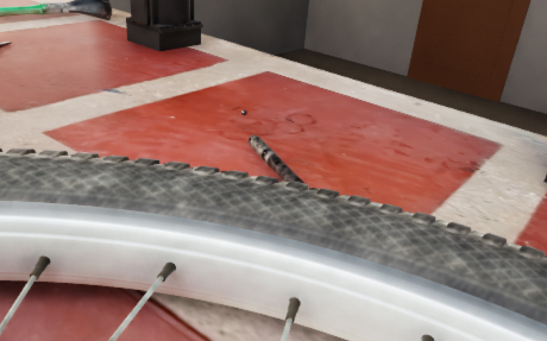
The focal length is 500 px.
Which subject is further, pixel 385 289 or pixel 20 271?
pixel 20 271

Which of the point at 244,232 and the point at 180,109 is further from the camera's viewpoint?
the point at 180,109

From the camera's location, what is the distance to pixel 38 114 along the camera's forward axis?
1.227 feet

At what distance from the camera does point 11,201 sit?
18.6 centimetres

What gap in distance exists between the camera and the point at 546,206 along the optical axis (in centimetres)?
30.5

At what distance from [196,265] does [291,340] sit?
0.049m

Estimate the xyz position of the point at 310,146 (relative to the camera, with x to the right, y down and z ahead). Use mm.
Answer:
(27, -17, 358)

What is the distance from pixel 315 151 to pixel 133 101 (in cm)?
16.4

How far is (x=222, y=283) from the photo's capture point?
0.180 meters

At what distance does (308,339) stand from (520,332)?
7.7 cm

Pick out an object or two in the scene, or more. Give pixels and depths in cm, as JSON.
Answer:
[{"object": "green handled brush", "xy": [92, 1], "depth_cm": 65.9}, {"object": "black axle", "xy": [272, 162], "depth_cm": 31.1}]

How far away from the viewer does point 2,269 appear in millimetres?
183

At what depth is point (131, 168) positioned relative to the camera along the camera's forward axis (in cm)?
20.0

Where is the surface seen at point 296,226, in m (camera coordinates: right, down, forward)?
(0.009, 0.021, 0.184)

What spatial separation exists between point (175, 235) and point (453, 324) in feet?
0.323

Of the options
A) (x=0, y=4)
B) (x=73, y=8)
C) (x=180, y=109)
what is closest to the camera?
(x=180, y=109)

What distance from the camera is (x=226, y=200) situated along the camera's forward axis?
19.1 centimetres

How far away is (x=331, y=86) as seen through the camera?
0.492 m
